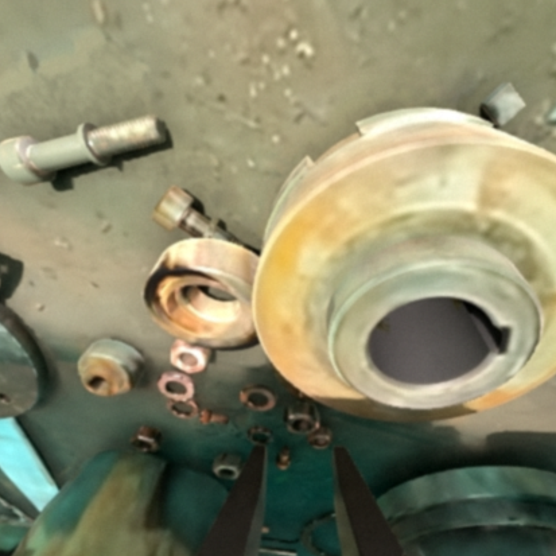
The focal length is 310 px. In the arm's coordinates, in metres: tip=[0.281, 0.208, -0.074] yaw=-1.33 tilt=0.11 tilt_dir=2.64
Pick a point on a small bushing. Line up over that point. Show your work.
Small bushing: at (109, 377)
Where the gripper would land: (302, 411)
Error right in the picture ≈ -0.062 m
Error up in the picture ≈ 0.028 m
Picture right, in the arm's axes = (cos(yaw), sin(yaw)) = (cos(-1.33), sin(-1.33)) = (0.238, -0.971)
Picture up, in the arm's axes = (-sin(yaw), cos(yaw)) = (0.971, 0.238)
Move = error right × picture right + error up × picture up = -0.062 × (0.238, -0.971) + 0.028 × (0.971, 0.238) = (0.012, 0.067) m
Goal = tip + move = (0.281, 0.208) + (0.012, 0.067) = (0.293, 0.275) m
Distance to move = √(0.012² + 0.067²) = 0.068 m
Lined up to begin with (within 0.02 m)? 0.068 ≥ 0.02, so no
